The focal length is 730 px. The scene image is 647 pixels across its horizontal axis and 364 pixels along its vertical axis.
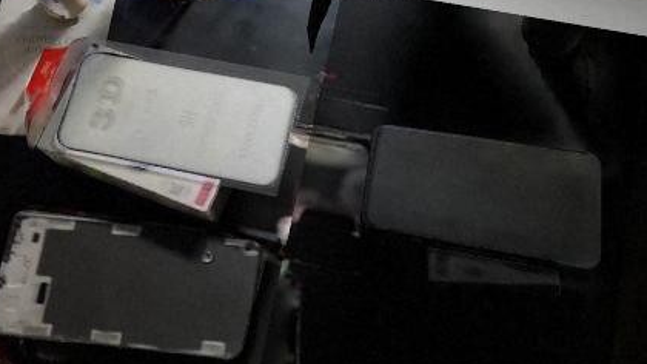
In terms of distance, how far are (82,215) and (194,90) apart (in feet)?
0.344

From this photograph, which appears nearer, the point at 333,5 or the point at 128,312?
the point at 128,312

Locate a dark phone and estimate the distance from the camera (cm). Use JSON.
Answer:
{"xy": [552, 207], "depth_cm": 44.6}

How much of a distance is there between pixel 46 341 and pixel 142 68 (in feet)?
0.585

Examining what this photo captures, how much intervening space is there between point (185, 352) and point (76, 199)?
0.130m

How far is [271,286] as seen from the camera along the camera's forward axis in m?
0.451

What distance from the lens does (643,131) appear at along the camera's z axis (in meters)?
0.452

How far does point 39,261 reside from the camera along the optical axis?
44.1 cm

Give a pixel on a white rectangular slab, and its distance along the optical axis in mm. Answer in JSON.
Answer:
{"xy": [245, 117], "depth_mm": 446}

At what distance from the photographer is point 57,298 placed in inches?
17.06

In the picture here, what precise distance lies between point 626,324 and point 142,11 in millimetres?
370

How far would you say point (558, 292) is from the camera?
0.437 m

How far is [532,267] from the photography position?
0.442 meters

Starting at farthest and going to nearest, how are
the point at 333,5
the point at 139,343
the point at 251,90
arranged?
the point at 333,5 > the point at 251,90 > the point at 139,343

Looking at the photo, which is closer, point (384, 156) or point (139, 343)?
point (139, 343)

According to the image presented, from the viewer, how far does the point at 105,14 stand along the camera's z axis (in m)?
0.509

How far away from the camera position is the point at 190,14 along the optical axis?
1.667 ft

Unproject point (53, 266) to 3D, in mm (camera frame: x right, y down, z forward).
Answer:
(-163, 51, 440)

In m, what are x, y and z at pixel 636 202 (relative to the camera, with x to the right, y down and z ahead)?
(0.184, 0.012, 0.437)
